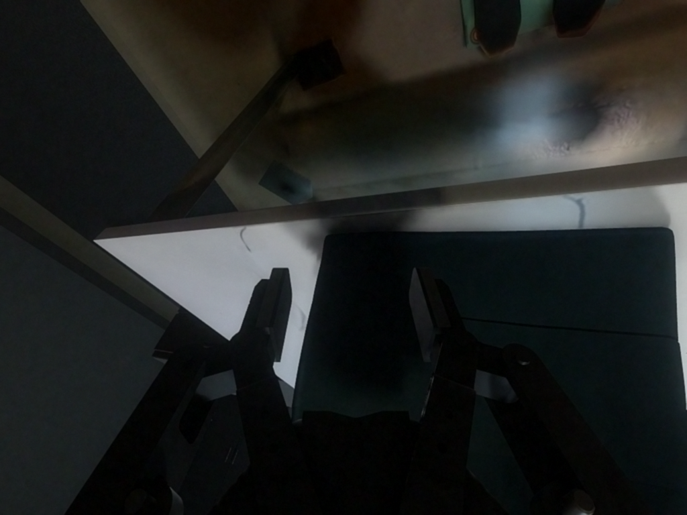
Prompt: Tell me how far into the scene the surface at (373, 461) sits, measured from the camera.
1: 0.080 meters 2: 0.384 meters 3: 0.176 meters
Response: 1: 0.080 meters

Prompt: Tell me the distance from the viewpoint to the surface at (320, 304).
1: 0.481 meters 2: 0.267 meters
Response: 2: 0.267 meters

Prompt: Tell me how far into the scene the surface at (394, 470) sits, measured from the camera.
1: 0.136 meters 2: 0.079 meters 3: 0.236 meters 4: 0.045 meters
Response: 2: 0.079 meters

